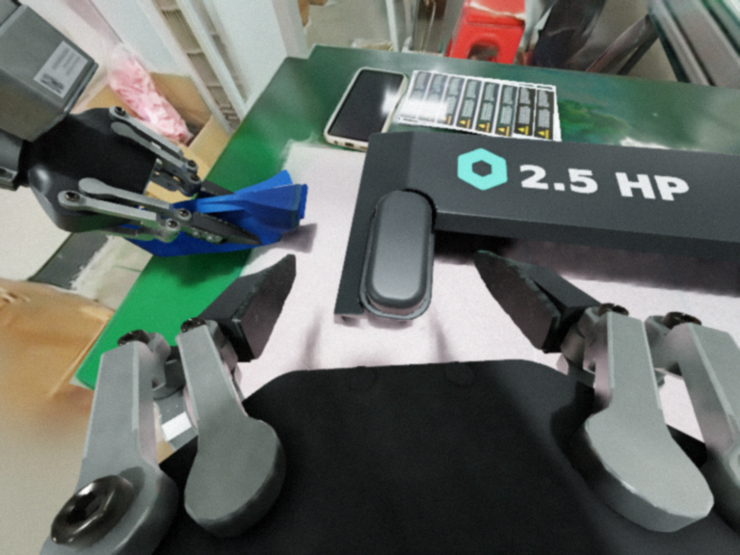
What depth would a depth sensor at the camera report for the black plastic housing at (x=542, y=208)? Answer in a sentence. -> The black plastic housing at (x=542, y=208) sits about 6.7 inches away.
In three-dimensional space, how far apart are the surface at (x=2, y=13) and the black phone at (x=358, y=110)? Tell me briefly. -> 12.2 inches or so.
How much further from the camera does the surface at (x=161, y=90) appear to be than the warning sticker sheets at (x=527, y=107)? Tell me briefly. -> Around 34.4 inches deeper.
Distance of the black phone at (x=358, y=110) from the lens? Tell me briefly. -> 13.0 inches from the camera.
